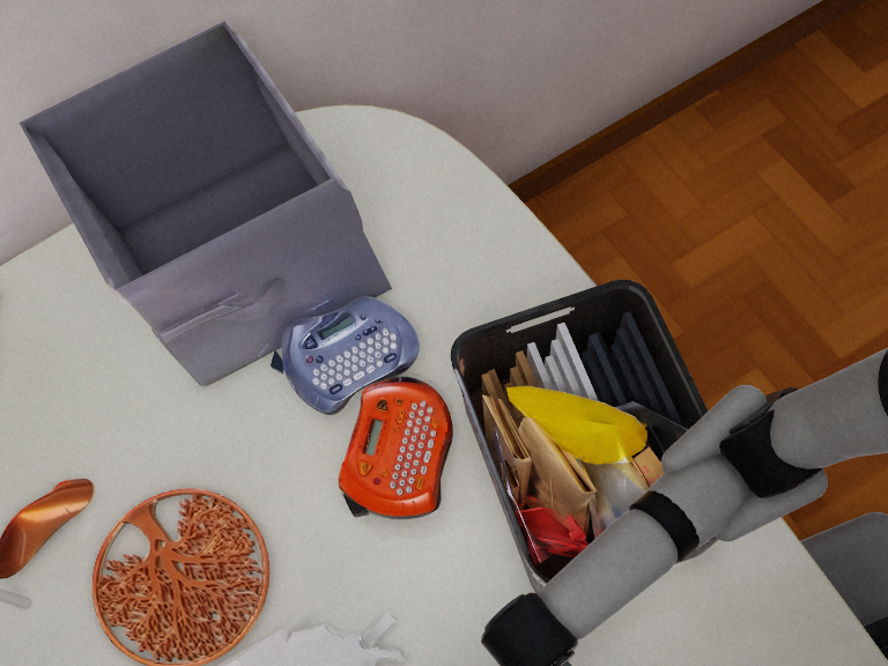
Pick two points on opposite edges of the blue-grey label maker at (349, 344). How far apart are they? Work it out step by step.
Real size ≈ 15.9 cm
Edges: (289, 382), (401, 313)
Size in the image = √((401 − 289)² + (382 − 313)²) = 132 px
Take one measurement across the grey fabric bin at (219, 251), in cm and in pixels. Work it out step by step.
Real size ≈ 27.7 cm
Edges: (96, 265), (317, 145)
Size in the image = √((317 − 96)² + (265 − 145)²) = 251 px
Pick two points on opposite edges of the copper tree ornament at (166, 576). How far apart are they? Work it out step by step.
Real size ≈ 21.1 cm
Edges: (92, 576), (269, 576)
Size in the image = 269 − 92 = 177 px
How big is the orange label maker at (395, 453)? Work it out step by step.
Real size ≈ 16.8 cm
Edges: (384, 517), (410, 377)
Size in the image = √((410 − 384)² + (517 − 377)²) = 142 px
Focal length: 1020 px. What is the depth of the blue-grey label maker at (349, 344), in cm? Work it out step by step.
Distance = focal length × real size ÷ size in the image = 1020 × 15.9 ÷ 132 = 122.9 cm
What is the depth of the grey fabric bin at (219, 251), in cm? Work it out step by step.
Distance = focal length × real size ÷ size in the image = 1020 × 27.7 ÷ 251 = 112.6 cm
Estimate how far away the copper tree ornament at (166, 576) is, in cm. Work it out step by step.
Distance = focal length × real size ÷ size in the image = 1020 × 21.1 ÷ 177 = 121.6 cm
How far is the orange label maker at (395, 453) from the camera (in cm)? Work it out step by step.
Distance = focal length × real size ÷ size in the image = 1020 × 16.8 ÷ 142 = 120.7 cm
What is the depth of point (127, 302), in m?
1.105
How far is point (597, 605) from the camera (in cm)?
85.7
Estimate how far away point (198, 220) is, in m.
1.380
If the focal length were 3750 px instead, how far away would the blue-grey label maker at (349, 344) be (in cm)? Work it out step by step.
Distance = focal length × real size ÷ size in the image = 3750 × 15.9 ÷ 132 = 451.7 cm
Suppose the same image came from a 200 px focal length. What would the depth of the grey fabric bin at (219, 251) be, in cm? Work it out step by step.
Distance = focal length × real size ÷ size in the image = 200 × 27.7 ÷ 251 = 22.1 cm
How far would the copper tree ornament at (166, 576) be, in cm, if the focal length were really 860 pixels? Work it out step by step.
Distance = focal length × real size ÷ size in the image = 860 × 21.1 ÷ 177 = 102.5 cm
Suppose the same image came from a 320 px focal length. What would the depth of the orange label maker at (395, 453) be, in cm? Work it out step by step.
Distance = focal length × real size ÷ size in the image = 320 × 16.8 ÷ 142 = 37.9 cm
